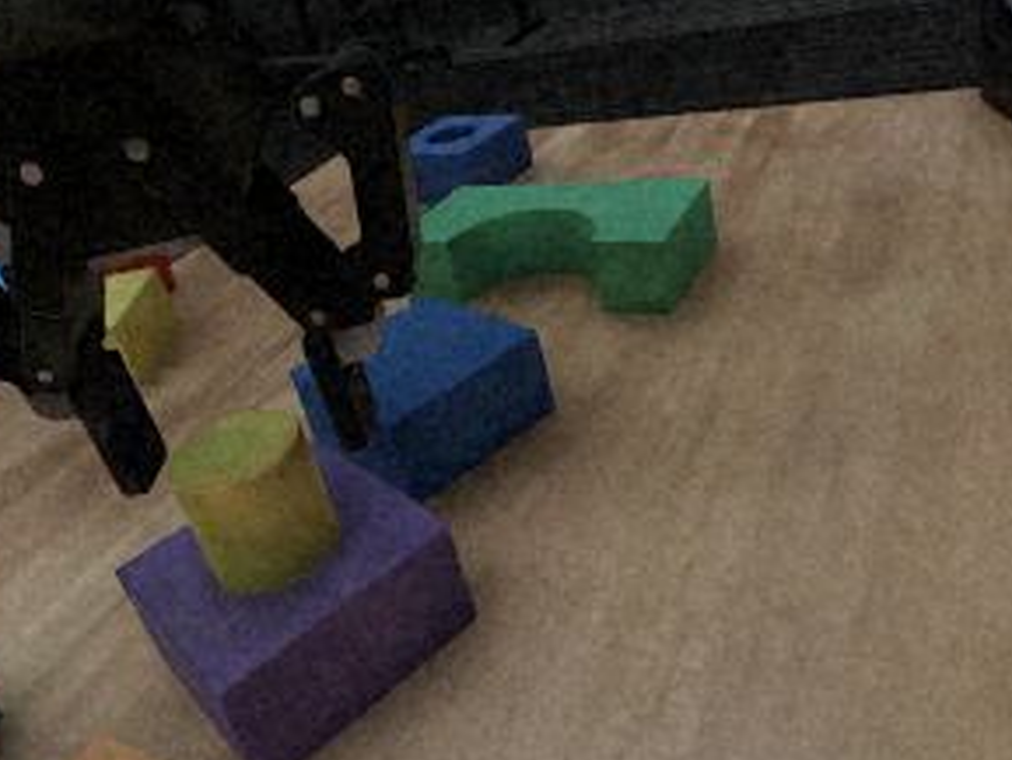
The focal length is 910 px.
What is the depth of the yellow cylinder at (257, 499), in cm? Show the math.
Actual size ~ 5.2 cm
Edges: (218, 420), (298, 581)
Apparent size = sqrt((298 - 218)**2 + (581 - 420)**2) = 180 px
Depth = focal length * actual size / apparent size = 910 * 5.2 / 180 = 26.3 cm
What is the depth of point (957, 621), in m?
0.24
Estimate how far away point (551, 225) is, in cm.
47.5
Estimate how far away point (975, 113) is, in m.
0.56
